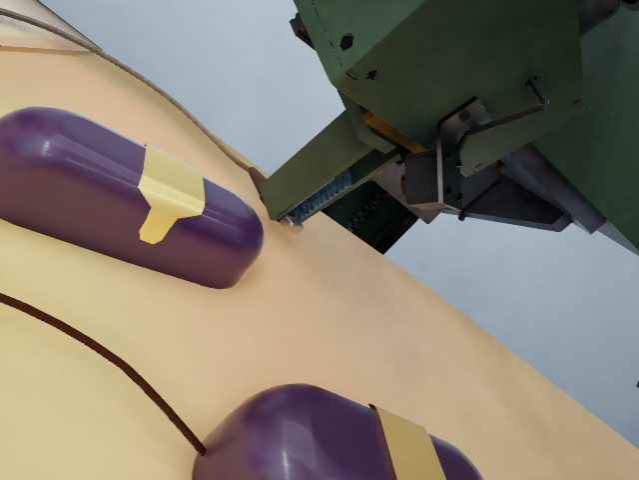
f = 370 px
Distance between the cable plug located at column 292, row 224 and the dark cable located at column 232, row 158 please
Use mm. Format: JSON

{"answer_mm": 71}

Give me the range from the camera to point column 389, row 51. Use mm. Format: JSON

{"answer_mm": 114}

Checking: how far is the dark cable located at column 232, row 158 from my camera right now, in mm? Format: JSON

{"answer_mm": 253}

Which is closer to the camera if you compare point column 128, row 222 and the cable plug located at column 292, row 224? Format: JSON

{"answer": "point column 128, row 222"}

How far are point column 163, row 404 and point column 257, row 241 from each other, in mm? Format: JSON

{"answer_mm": 76}

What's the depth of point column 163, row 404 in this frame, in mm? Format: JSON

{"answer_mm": 93}

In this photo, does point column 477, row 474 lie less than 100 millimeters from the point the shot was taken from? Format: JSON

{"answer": false}

